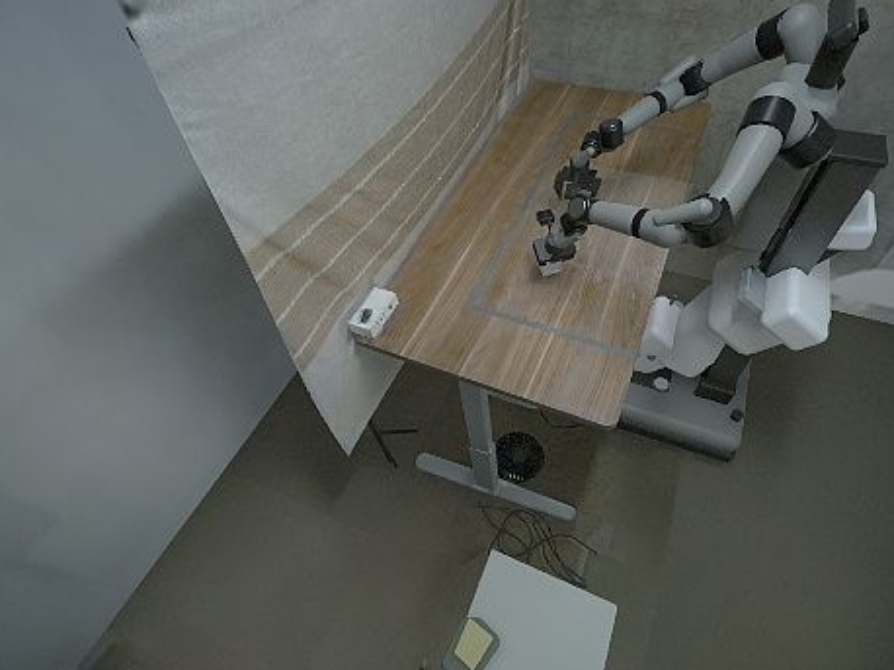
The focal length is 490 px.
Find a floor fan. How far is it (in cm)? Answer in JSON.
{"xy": [526, 452], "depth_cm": 192.8}
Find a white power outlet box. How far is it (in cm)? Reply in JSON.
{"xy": [369, 307], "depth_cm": 132.0}
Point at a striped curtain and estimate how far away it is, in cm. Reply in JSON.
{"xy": [313, 122], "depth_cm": 96.8}
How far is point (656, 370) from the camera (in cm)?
196.8
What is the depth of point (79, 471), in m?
1.487
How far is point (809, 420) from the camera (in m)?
2.004
